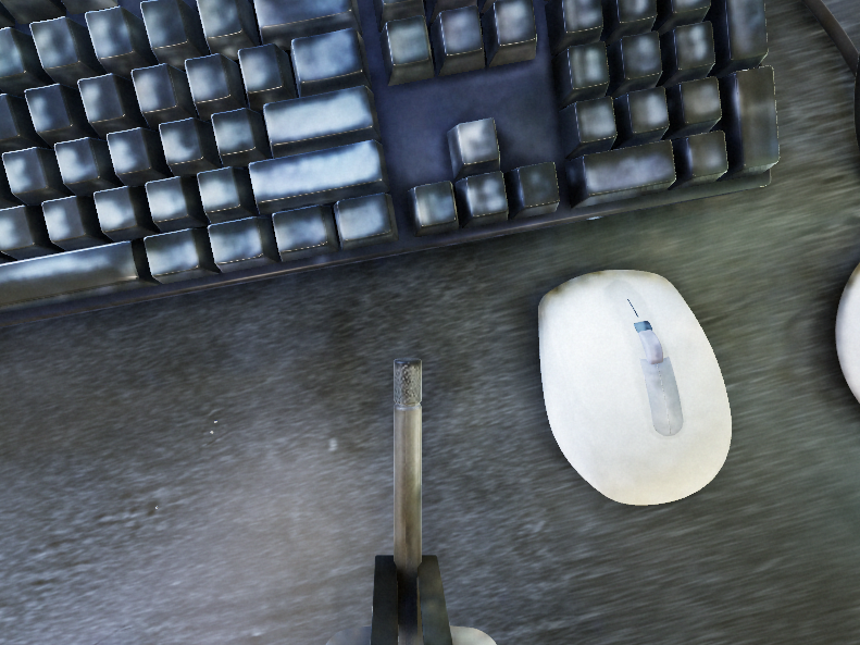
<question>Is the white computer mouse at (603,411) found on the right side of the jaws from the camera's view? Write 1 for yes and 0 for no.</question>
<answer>1</answer>
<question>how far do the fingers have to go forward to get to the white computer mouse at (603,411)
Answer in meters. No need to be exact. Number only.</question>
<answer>0.01</answer>
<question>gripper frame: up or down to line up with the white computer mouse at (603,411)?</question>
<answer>up</answer>
